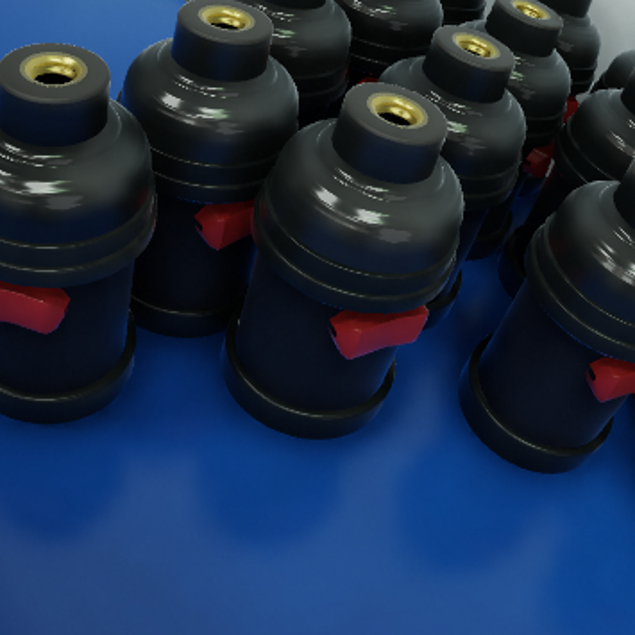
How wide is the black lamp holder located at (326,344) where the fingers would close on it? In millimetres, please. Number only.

37

